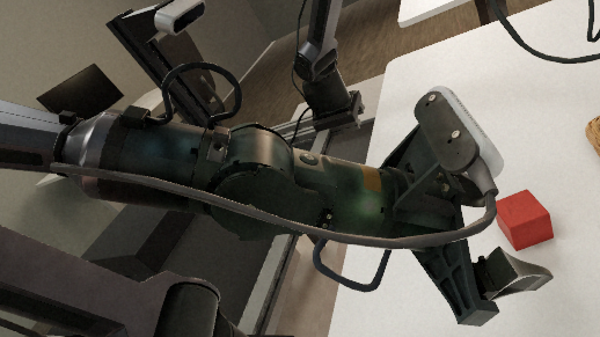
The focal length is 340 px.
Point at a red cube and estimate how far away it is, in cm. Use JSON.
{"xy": [528, 224], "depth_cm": 41.4}
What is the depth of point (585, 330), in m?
0.348
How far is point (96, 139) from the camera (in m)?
0.186
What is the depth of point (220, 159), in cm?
20.4
